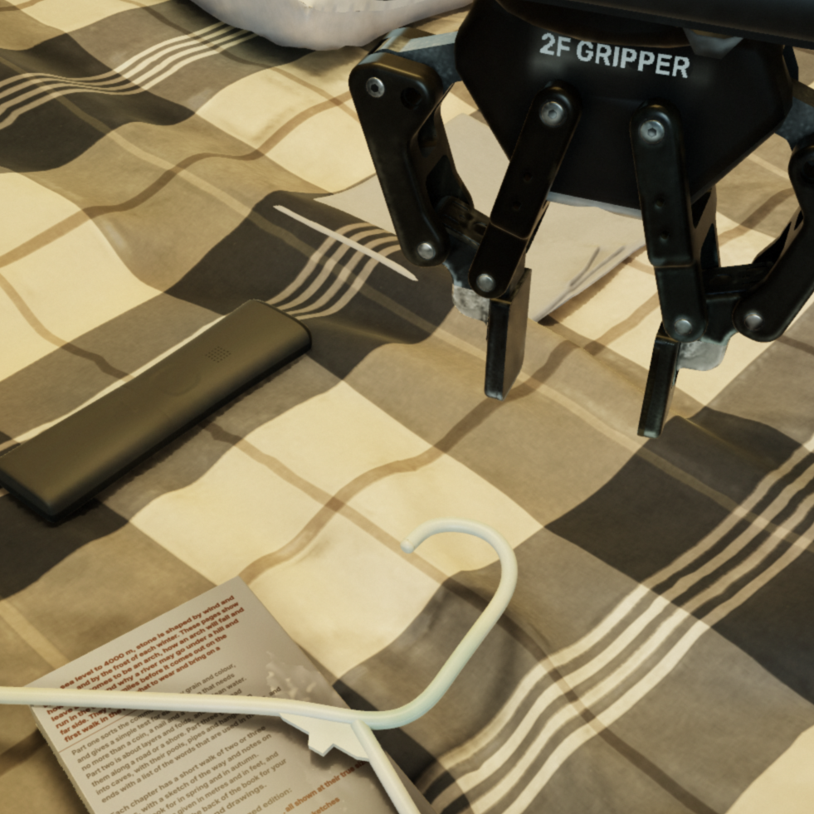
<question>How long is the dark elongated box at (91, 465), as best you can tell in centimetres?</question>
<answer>Around 18.8 centimeters, longest side.</answer>
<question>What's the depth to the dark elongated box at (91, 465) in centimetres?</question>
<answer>I'd estimate 59.0 centimeters.</answer>
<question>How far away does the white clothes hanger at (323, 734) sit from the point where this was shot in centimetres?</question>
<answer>Depth: 45.7 centimeters.</answer>
